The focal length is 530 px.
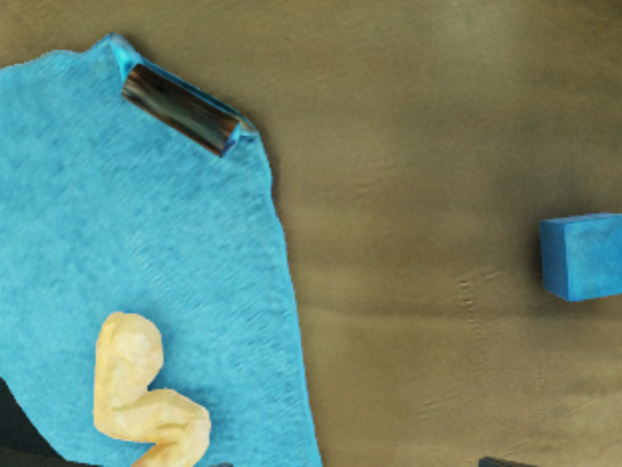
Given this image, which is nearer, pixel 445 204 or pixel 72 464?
pixel 72 464

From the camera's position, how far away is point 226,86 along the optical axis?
8.18 inches

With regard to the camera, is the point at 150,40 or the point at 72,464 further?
the point at 150,40

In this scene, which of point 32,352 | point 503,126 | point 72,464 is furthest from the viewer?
point 32,352

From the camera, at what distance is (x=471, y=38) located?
197 millimetres

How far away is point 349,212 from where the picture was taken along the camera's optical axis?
20.5 cm

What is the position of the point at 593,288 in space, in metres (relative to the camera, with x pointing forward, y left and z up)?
(0.169, -0.099, -0.021)

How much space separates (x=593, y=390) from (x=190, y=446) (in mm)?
168

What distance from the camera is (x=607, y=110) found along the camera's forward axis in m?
0.192

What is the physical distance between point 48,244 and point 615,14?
268 millimetres

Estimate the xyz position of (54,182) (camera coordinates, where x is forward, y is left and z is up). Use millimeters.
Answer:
(215, 113, 20)

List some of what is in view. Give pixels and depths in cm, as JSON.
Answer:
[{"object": "chicken wing", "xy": [120, 396], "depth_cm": 20.2}]

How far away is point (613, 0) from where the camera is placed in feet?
0.619

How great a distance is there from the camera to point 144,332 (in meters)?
0.197

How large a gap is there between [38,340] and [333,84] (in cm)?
17.4

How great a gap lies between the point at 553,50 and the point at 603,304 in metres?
0.108

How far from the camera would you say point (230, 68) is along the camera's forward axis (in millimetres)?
207

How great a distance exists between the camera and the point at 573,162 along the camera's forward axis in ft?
0.640
